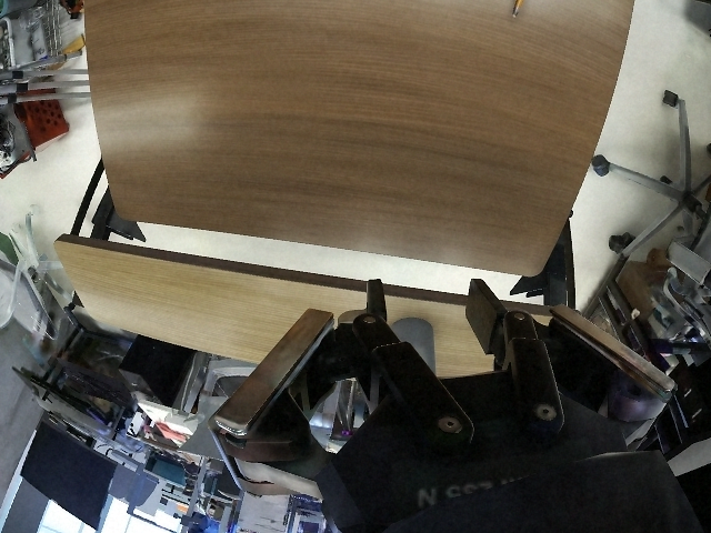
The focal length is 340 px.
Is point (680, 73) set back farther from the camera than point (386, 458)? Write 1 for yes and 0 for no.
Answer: 1
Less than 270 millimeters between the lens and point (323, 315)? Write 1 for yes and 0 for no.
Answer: 1
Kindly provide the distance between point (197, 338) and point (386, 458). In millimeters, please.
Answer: 365
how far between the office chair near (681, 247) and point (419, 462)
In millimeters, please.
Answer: 968
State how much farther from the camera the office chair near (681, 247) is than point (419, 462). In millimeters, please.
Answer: 509
